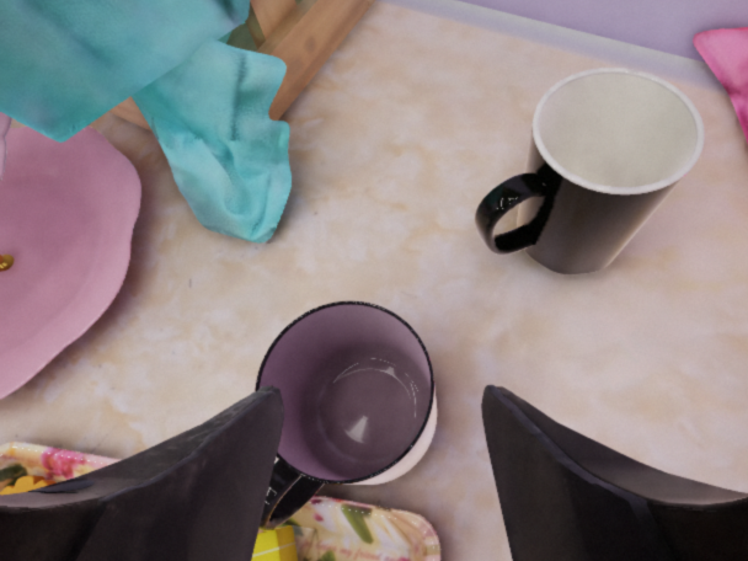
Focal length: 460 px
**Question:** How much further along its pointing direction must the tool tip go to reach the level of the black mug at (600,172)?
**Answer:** About 0.208 m.

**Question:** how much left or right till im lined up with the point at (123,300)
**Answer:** 0.207 m left.

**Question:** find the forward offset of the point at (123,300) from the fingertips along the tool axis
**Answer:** About 0.172 m.

